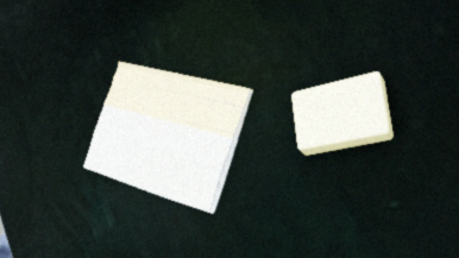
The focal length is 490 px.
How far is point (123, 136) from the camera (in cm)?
64.4
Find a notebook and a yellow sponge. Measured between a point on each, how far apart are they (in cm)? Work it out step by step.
Notebook: at (155, 109), depth ≈ 63.1 cm
Yellow sponge: at (338, 108), depth ≈ 51.7 cm
Offset in the image plane ≈ 22.4 cm
Depth offset = 63.1 - 51.7 = 11.4 cm
Distance = √(offset in the image plane² + depth offset²) = √(22.4² + 11.4²) = 25.1 cm
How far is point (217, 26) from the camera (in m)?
0.63
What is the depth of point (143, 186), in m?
0.62
